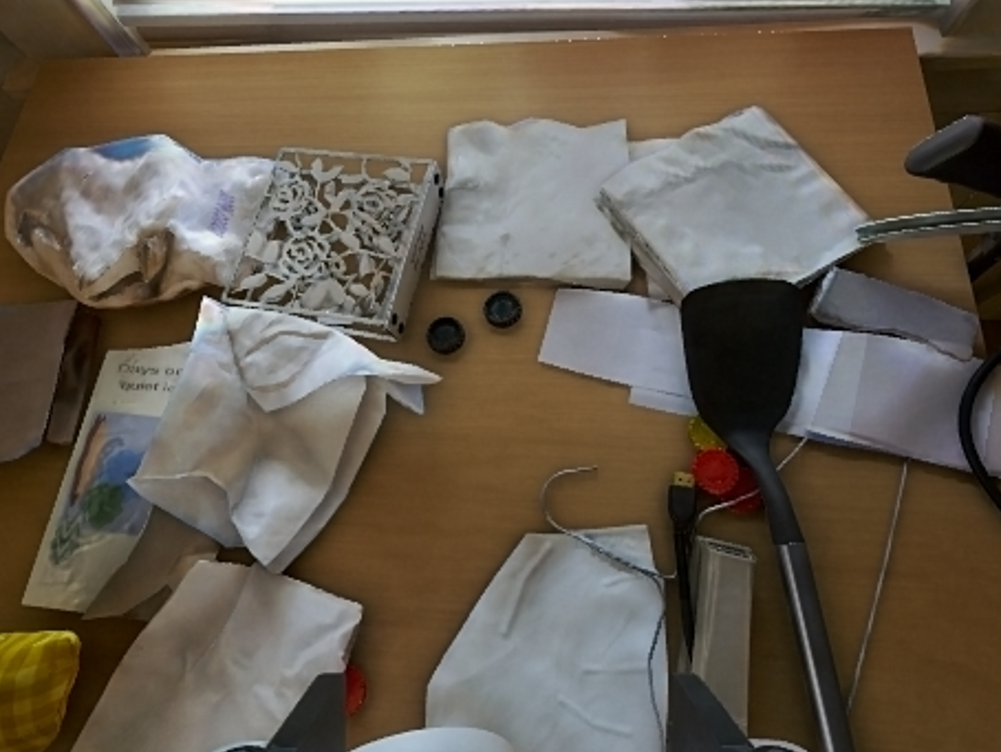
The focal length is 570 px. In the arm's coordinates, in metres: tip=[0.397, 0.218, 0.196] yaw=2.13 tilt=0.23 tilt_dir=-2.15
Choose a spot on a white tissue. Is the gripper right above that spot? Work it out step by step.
White tissue: pixel (523, 667)
Where the gripper would land: (540, 607)
Gap right in the image ≈ -0.013 m
Gap up in the image ≈ -0.037 m
Image right, in the arm's axes = (cos(yaw), sin(yaw)) = (cos(2.13), sin(2.13)) = (-0.531, 0.848)
Image up, in the arm's axes = (-sin(yaw), cos(yaw)) = (-0.848, -0.531)
Move = gap right × image right + gap up × image up = -0.013 × (-0.531, 0.848) + (-0.037) × (-0.848, -0.531) = (0.038, 0.009) m
Target = tip + move = (0.397, 0.218) + (0.038, 0.009) = (0.435, 0.227) m
Distance to move = √(0.038² + 0.009²) = 0.039 m
Lined up (within 0.02 m)? 0.039 ≥ 0.02, so no
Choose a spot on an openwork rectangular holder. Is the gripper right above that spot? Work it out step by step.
Openwork rectangular holder: pixel (415, 234)
Where the gripper would land: (540, 607)
Gap right in the image ≈ -0.095 m
Gap up in the image ≈ 0.284 m
Image right, in the arm's axes = (cos(yaw), sin(yaw)) = (cos(2.13), sin(2.13)) = (-0.531, 0.848)
Image up, in the arm's axes = (-sin(yaw), cos(yaw)) = (-0.848, -0.531)
Move = gap right × image right + gap up × image up = -0.095 × (-0.531, 0.848) + 0.284 × (-0.848, -0.531) = (-0.190, -0.231) m
Target = tip + move = (0.397, 0.218) + (-0.190, -0.231) = (0.207, -0.013) m
Distance to move = √((-0.190)² + (-0.231)²) = 0.299 m
Lined up (within 0.02 m)? 0.299 ≥ 0.02, so no
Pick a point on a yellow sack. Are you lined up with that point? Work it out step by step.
Yellow sack: pixel (18, 684)
Where the gripper would land: (540, 607)
Gap right in the image ≈ -0.333 m
Gap up in the image ≈ -0.043 m
Image right, in the arm's axes = (cos(yaw), sin(yaw)) = (cos(2.13), sin(2.13)) = (-0.531, 0.848)
Image up, in the arm's axes = (-sin(yaw), cos(yaw)) = (-0.848, -0.531)
Move = gap right × image right + gap up × image up = -0.333 × (-0.531, 0.848) + (-0.043) × (-0.848, -0.531) = (0.213, -0.260) m
Target = tip + move = (0.397, 0.218) + (0.213, -0.260) = (0.610, -0.042) m
Distance to move = √(0.213² + (-0.260)²) = 0.336 m
Lined up (within 0.02 m)? 0.336 ≥ 0.02, so no
